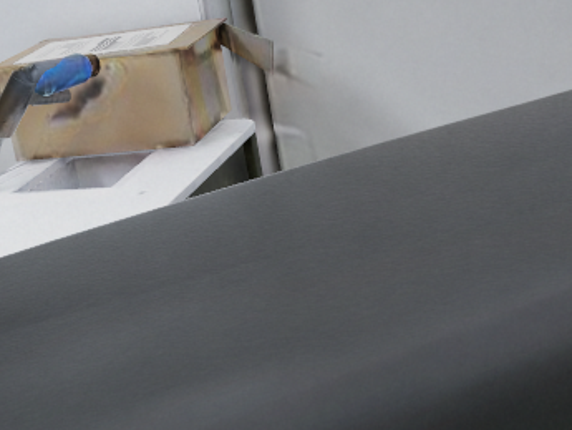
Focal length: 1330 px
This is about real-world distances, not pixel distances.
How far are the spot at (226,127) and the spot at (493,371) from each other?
About 1584 millimeters, straight-line.
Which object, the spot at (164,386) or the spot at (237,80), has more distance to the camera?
The spot at (237,80), I'd say.
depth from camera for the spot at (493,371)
I'd say 147 millimeters.
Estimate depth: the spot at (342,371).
Maybe 146 millimeters.
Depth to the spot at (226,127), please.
Somewhere near 1722 millimeters.
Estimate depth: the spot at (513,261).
It's roughly 168 millimeters from the lens.
